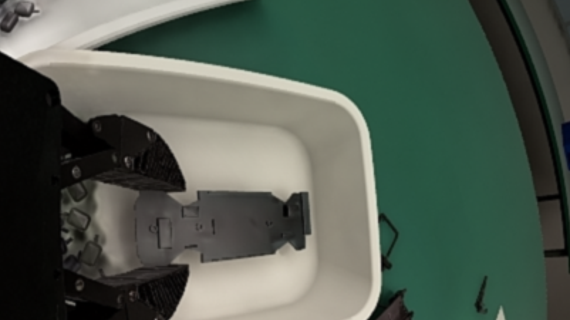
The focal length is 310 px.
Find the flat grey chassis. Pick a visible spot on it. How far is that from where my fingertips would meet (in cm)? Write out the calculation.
Where the fingertips would meet: at (169, 228), depth ~ 18.7 cm
Flat grey chassis: at (215, 231), depth ~ 19.9 cm
Forward = object depth - fingertip depth = 19.9 - 18.7 = 1.2 cm
Right of the fingertips ~ 2.7 cm
Down from the fingertips ~ 0.3 cm
Straight-line distance = sqrt(forward**2 + right**2 + down**2) = sqrt(1.2**2 + 2.7**2 + 0.3**2) = 3.0 cm
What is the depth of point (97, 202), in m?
0.18
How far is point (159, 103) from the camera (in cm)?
19.2
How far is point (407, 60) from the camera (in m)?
0.41
